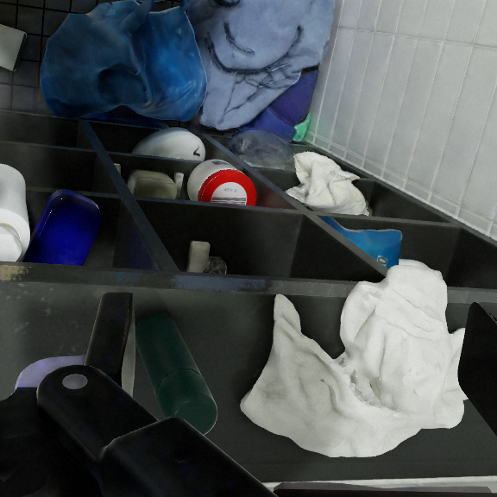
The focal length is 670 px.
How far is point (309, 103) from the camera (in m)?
1.502
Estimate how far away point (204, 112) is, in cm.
141.7
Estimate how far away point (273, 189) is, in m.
1.027
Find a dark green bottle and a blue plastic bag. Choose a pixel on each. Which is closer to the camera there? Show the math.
Dark green bottle: pixel (158, 358), depth: about 52.3 cm
Blue plastic bag: pixel (78, 72), depth: about 124.7 cm
Comparison: 52.3 < 124.7
Closer: dark green bottle
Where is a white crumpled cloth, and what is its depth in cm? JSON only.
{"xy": [418, 390], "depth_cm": 58.4}
